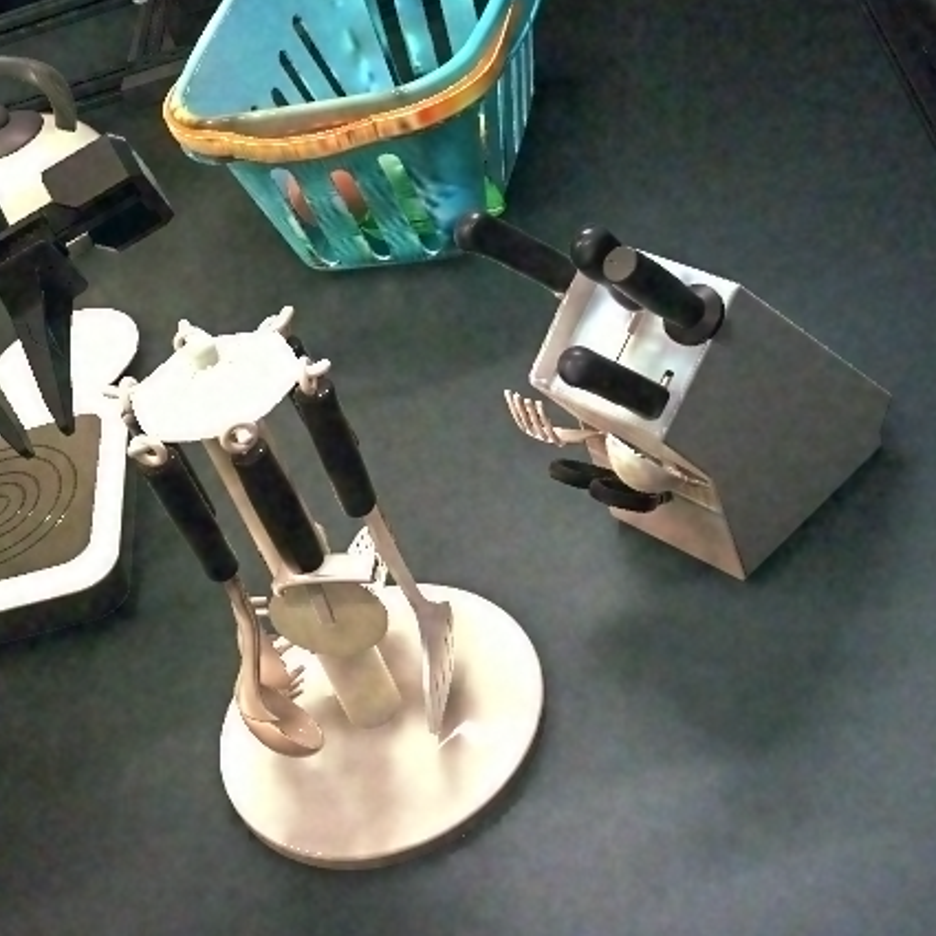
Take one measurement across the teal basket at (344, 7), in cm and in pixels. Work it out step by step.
Actual size ≈ 20.0 cm
Edges: (196, 46), (532, 86)
Size in the image = √((532 - 196)² + (86 - 46)²) = 338 px
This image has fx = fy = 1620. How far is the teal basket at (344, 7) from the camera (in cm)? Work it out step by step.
Depth = focal length × actual size / size in the image = 1620 × 20.0 / 338 = 95.9 cm
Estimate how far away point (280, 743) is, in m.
0.607
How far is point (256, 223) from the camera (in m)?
1.005
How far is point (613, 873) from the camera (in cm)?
58.5
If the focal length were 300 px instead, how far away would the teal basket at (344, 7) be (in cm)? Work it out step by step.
Depth = focal length × actual size / size in the image = 300 × 20.0 / 338 = 17.8 cm
